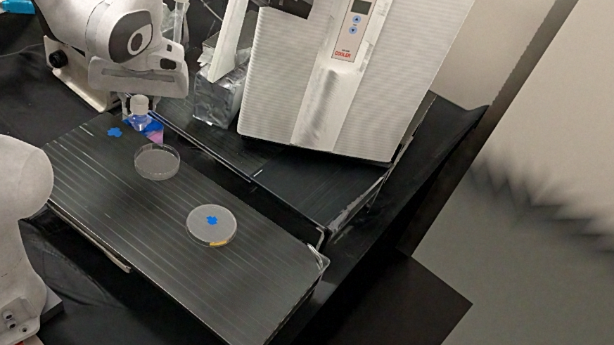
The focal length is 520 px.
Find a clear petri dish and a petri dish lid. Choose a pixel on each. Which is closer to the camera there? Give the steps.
Clear petri dish: at (155, 154), depth: about 105.7 cm
Petri dish lid: at (204, 219), depth: about 95.2 cm
Compare the depths: 95.2 < 105.7
Answer: petri dish lid
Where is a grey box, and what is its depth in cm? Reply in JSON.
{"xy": [227, 64], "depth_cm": 107.3}
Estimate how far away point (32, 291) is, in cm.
87.9
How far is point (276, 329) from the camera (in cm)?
91.2
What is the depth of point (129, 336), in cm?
95.8
